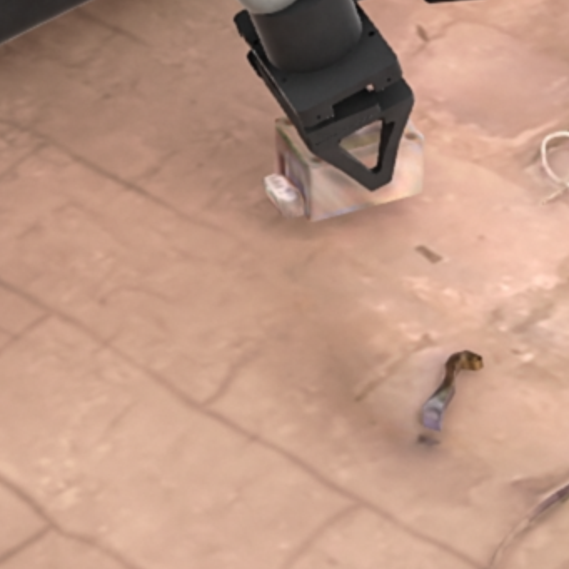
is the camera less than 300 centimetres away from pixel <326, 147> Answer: Yes
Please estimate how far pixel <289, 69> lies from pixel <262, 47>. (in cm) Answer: 3 centimetres
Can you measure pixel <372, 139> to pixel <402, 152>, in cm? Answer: 2 centimetres
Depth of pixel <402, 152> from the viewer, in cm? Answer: 150 centimetres
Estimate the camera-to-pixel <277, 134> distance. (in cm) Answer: 152 centimetres
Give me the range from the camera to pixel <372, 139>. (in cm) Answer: 150 centimetres
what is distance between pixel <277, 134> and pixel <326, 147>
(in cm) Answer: 8 centimetres
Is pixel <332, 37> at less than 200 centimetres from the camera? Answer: Yes
